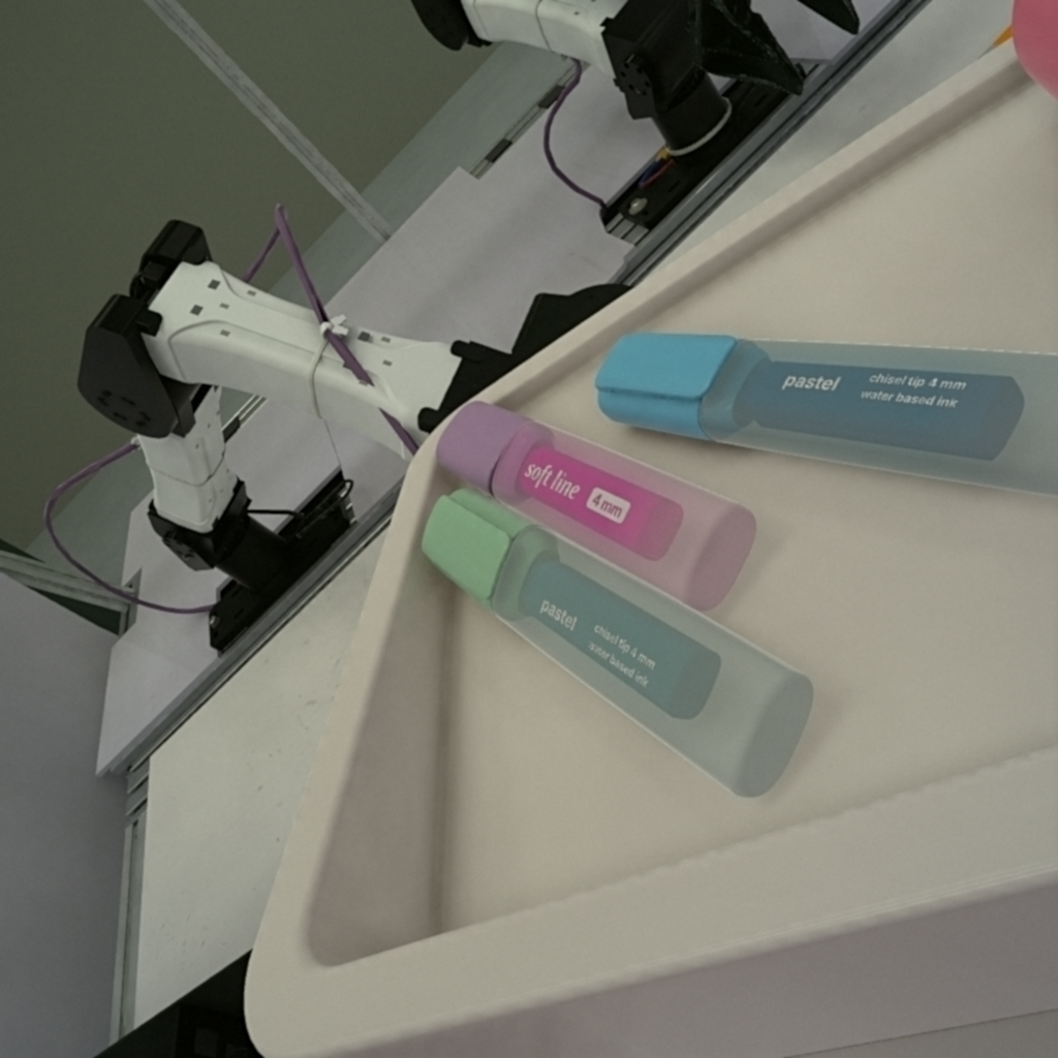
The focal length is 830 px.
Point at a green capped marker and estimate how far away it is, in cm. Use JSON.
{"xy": [765, 707], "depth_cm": 13.4}
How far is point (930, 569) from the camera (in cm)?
14.7
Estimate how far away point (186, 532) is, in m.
0.765
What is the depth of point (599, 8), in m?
0.733
